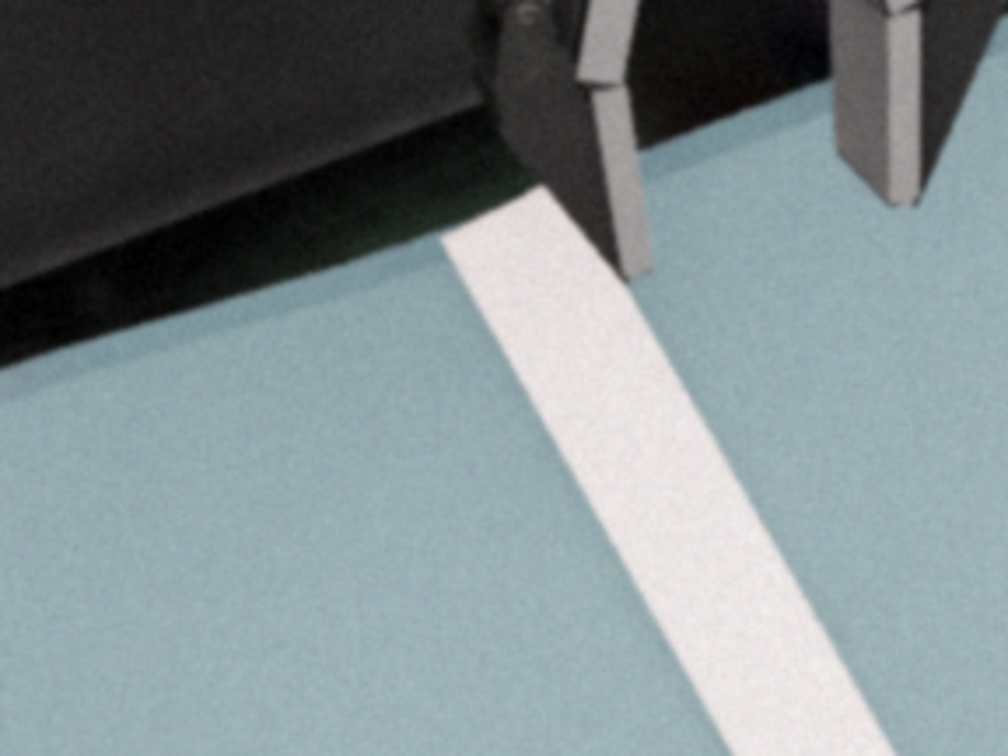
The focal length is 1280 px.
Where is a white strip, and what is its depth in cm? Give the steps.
Location: (645, 470)
Opposite edges: (672, 647), (793, 578)
Size in pixels = sqrt((793 - 672)**2 + (647 - 578)**2) = 139 px
Real size ~ 3.5 cm
Depth = focal length * real size / size in pixels = 1280 * 3.5 / 139 = 32.2 cm
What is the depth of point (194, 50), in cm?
95.3
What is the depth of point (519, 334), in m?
0.322
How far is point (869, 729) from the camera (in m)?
0.319
